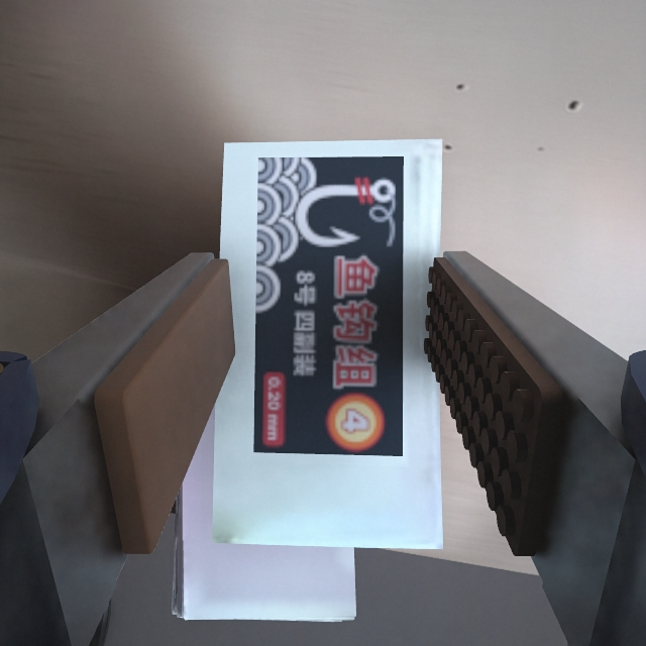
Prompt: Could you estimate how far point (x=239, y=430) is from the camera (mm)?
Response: 104 mm

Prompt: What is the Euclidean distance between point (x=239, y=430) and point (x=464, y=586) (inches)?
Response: 35.9 in

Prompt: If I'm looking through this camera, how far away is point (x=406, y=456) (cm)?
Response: 10.1 cm

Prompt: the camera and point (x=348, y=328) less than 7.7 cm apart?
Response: no

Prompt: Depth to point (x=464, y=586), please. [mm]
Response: 869 mm

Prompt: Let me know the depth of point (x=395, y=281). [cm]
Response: 10.3 cm

